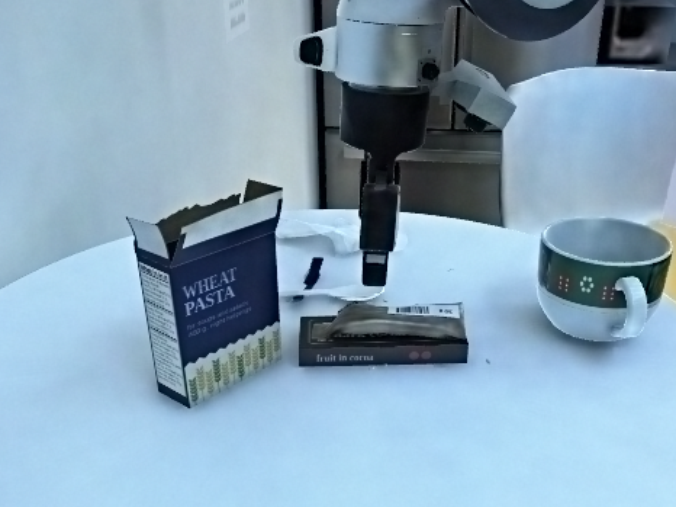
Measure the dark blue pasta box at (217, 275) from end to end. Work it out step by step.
Physical span ≈ 15.5 cm
Edge pixels: (204, 205), (237, 383)
Apparent span = sqrt((237 - 204)^2 + (383 - 205)^2) = 181 px
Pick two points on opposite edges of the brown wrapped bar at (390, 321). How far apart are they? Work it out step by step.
Physical span ≈ 12.0 cm
Edge pixels: (332, 321), (463, 321)
Apparent span = 463 - 332 = 131 px
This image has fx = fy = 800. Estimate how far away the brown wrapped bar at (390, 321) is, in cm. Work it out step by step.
Distance from the camera = focal length * physical span / apparent span = 800 * 12.0 / 131 = 73.3 cm
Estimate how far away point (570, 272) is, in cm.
72.2
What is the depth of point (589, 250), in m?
0.817
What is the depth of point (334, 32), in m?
0.640
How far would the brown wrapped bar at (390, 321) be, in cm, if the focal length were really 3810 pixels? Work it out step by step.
Distance from the camera = focal length * physical span / apparent span = 3810 * 12.0 / 131 = 349.0 cm
